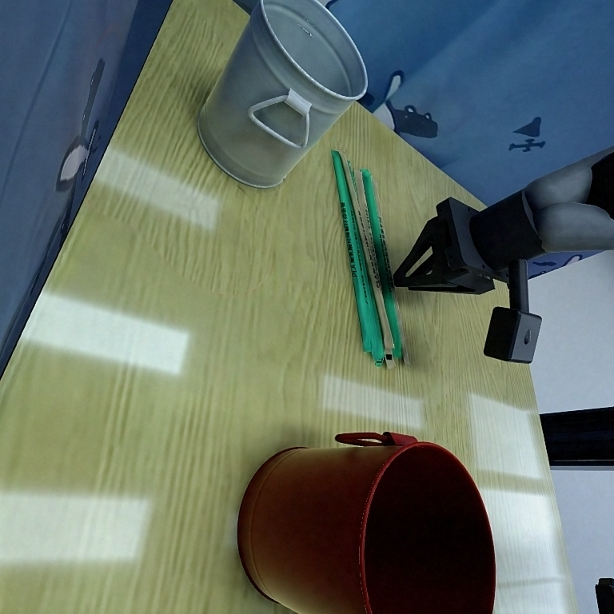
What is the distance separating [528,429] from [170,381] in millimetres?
477

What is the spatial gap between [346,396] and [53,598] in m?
0.224

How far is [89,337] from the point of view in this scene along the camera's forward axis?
0.727 feet

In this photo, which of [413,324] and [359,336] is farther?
[413,324]

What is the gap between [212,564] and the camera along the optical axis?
22.1 cm

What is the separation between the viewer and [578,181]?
0.278 metres

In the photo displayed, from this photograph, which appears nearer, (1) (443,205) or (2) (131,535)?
(2) (131,535)

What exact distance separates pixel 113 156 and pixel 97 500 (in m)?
0.227

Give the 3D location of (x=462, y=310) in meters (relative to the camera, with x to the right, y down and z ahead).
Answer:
(0.208, 0.005, 0.494)

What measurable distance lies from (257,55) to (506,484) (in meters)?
0.490

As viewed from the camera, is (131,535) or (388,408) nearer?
(131,535)

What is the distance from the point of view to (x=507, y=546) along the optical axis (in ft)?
1.276

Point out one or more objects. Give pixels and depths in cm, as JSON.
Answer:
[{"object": "white metal bucket", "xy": [295, 105], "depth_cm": 25.6}, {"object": "green straw", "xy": [353, 253], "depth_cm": 38.8}, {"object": "red metal container", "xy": [299, 512], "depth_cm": 19.3}, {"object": "tan straw", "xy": [403, 350], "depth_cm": 38.2}]

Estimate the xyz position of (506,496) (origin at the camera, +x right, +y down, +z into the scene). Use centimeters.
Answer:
(22.5, 21.4, 41.6)

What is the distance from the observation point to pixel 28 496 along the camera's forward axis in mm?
183

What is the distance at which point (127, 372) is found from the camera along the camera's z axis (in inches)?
8.96

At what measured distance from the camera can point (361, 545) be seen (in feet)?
0.495

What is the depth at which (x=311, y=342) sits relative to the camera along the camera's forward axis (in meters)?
0.322
